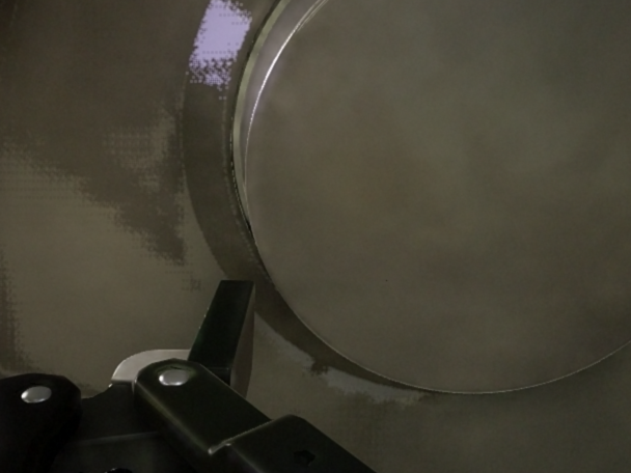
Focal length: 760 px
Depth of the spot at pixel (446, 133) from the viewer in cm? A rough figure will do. 13 centimetres
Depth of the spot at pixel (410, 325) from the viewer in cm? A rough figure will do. 14 centimetres
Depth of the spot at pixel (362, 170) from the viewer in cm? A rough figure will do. 13 centimetres
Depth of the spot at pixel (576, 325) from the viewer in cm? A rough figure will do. 14 centimetres
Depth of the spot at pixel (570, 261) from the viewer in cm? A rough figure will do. 14 centimetres
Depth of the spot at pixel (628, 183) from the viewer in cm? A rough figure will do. 13 centimetres
